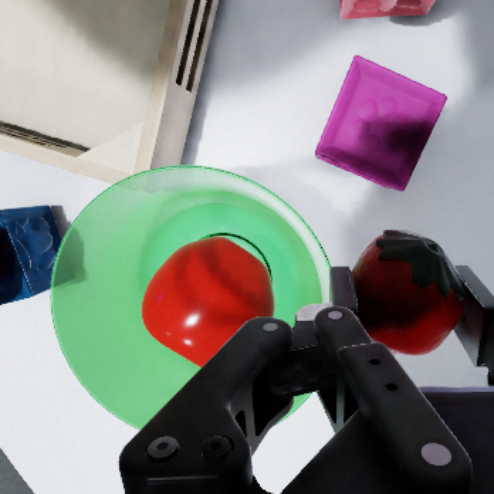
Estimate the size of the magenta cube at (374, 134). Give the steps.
True span: about 5.5 cm
Opposite edges: (356, 175), (401, 75)
Apparent span = sqrt((401 - 356)^2 + (175 - 75)^2) = 110 px
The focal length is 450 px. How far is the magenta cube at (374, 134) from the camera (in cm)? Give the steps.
Depth = focal length * true span / apparent span = 450 * 5.5 / 110 = 22.5 cm
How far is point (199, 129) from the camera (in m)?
0.295
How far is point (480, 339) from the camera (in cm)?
13.7
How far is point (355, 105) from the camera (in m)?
0.239
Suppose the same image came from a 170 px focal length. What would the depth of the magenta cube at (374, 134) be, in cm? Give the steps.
Depth = focal length * true span / apparent span = 170 * 5.5 / 110 = 8.5 cm
